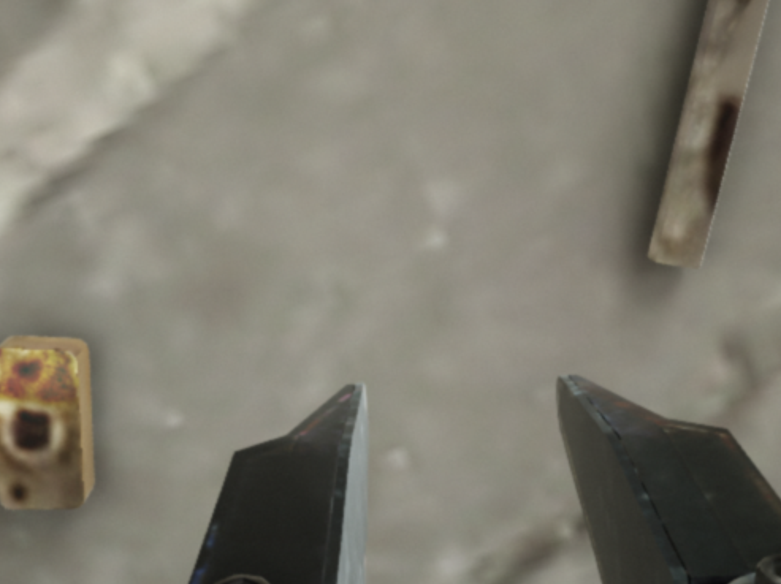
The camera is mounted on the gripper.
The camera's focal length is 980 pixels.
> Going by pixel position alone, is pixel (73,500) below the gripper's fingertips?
Yes.
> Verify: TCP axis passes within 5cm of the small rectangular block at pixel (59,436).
No
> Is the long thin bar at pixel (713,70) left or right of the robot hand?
The long thin bar at pixel (713,70) is positioned to the gripper's right.
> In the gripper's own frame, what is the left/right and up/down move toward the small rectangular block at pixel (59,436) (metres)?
To center the small rectangular block at pixel (59,436) on the tool axis, the gripper moves 0.084m left and 0.040m down.
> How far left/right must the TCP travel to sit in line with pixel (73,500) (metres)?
The TCP must translate sideways to align with pixel (73,500), by 0.082m left.
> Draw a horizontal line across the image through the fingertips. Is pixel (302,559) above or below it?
Pixel (302,559) appears below the fingertips in the image.
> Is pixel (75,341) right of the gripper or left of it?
To grasp pixel (75,341), the jaws have to slide left.
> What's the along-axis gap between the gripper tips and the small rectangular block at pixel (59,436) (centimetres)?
The forward distance from the fingertips along the approach axis to the small rectangular block at pixel (59,436) is 6.9cm.
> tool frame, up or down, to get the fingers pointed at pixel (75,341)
For pointing at pixel (75,341), the required vertical shift in the tool frame is down.
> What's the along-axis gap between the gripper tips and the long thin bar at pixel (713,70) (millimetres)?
In the gripper's forward direction, the gap from the tips to the long thin bar at pixel (713,70) measures 71mm.
